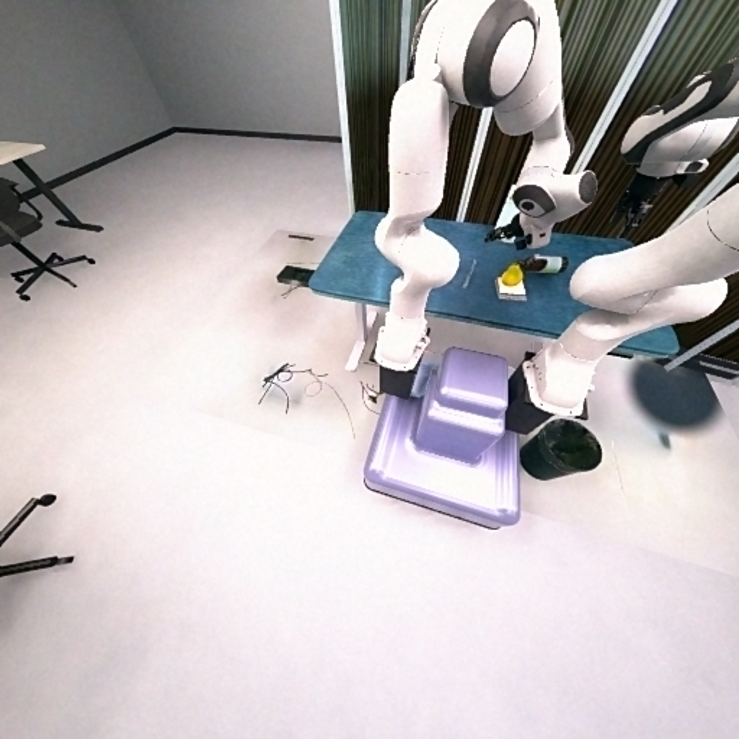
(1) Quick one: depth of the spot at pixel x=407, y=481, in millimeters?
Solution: roughly 1002 mm
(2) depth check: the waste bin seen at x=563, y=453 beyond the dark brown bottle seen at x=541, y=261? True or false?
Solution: true
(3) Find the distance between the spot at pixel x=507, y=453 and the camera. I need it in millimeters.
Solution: roughly 1030 mm
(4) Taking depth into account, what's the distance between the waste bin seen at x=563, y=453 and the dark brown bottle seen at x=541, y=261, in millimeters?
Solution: roughly 943 mm
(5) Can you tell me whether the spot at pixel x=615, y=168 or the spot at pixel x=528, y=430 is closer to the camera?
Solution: the spot at pixel x=528, y=430
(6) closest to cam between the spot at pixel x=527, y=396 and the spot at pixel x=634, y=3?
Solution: the spot at pixel x=527, y=396
